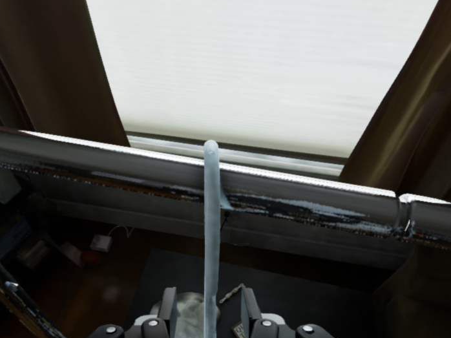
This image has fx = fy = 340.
Tell me whether the jaws would still fall short of the surface at (49, 322) once pushed 99 millimetres along their axis. Return a boolean. Answer: True
Say how far the tool tip is from the surface at (26, 311). Answer: About 283 millimetres straight-line.
In the gripper's own frame, what is the left/right and up/down move toward the surface at (49, 322)? Answer: Slide 204 millimetres to the left and 141 millimetres down.
